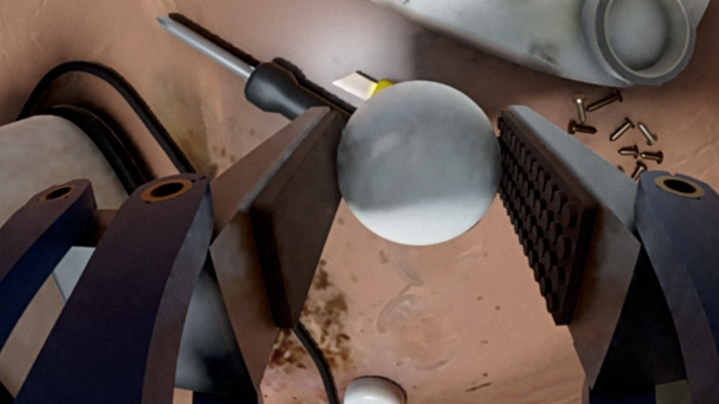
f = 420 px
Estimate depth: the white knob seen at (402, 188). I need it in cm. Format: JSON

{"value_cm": 8.9}

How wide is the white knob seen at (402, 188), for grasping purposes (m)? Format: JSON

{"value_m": 0.036}

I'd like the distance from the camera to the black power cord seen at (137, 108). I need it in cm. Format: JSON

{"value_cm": 18.1}

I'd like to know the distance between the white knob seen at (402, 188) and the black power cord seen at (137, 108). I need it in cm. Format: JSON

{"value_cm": 17.4}

